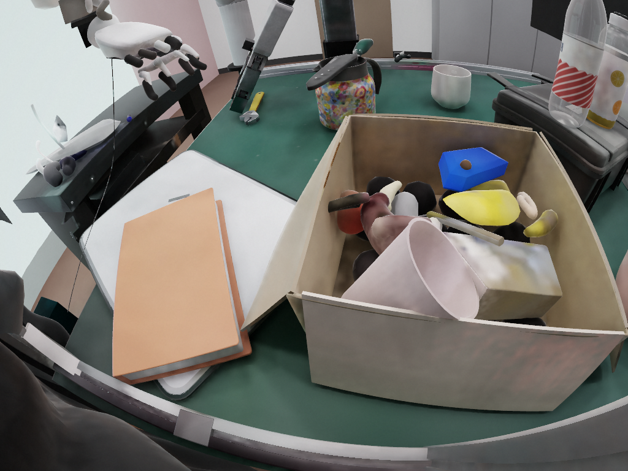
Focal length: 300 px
Operator: Between pixel 521,239 and the yellow toy fruit near 537,228, which is further from where the shot was taken?
Robot: pixel 521,239
Operator: Give me the depth of the white mug near 457,83. Don't use digits.
Robot: twenty inches
Operator: Camera-to-orange book near 187,296 range? Don't use digits.
Robot: twelve inches
